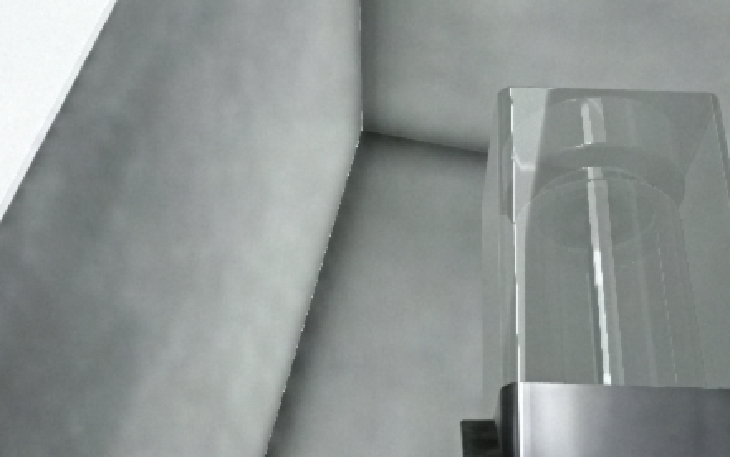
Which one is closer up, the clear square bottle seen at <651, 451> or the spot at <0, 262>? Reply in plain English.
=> It's the spot at <0, 262>.
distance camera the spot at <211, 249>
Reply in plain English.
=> It's 133 mm away.
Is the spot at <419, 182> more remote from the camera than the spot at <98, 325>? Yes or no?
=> yes
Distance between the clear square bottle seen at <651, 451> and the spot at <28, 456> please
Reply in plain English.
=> About 97 mm.
